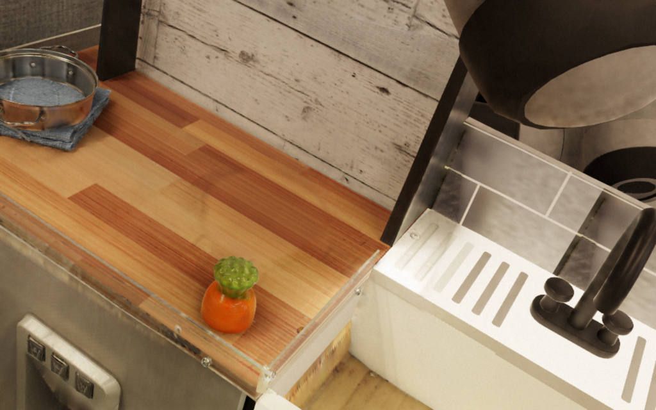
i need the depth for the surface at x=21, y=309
I'd say 586 mm.

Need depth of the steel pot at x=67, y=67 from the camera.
641 mm from the camera.

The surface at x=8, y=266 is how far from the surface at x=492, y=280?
Just about 403 mm.

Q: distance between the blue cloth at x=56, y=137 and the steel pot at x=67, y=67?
91 mm or so.

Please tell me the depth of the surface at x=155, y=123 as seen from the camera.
It's roughly 657 mm from the lens.

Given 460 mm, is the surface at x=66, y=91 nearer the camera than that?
No.

